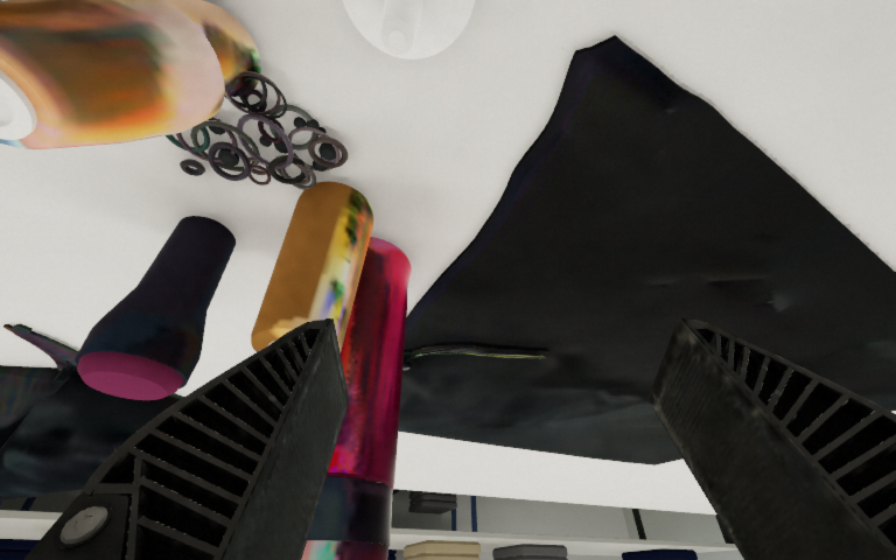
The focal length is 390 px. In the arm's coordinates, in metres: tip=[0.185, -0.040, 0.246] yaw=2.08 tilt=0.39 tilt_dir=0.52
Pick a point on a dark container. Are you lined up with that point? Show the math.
Dark container: pixel (112, 354)
Spot straight below the gripper: (461, 79)
Error right in the image ≈ -0.177 m
Error up in the image ≈ -0.085 m
Image right, in the arm's axes = (cos(yaw), sin(yaw)) = (cos(2.08), sin(2.08)) = (-0.487, 0.873)
Image up, in the arm's axes = (-sin(yaw), cos(yaw)) = (-0.873, -0.487)
Move = error right × image right + error up × image up = -0.177 × (-0.487, 0.873) + (-0.085) × (-0.873, -0.487) = (0.160, -0.113) m
Goal = tip + move = (0.185, -0.040) + (0.160, -0.113) = (0.345, -0.153) m
Distance to move = √(0.160² + (-0.113)²) = 0.196 m
Lined up (within 0.02 m)? 0.196 ≥ 0.02, so no
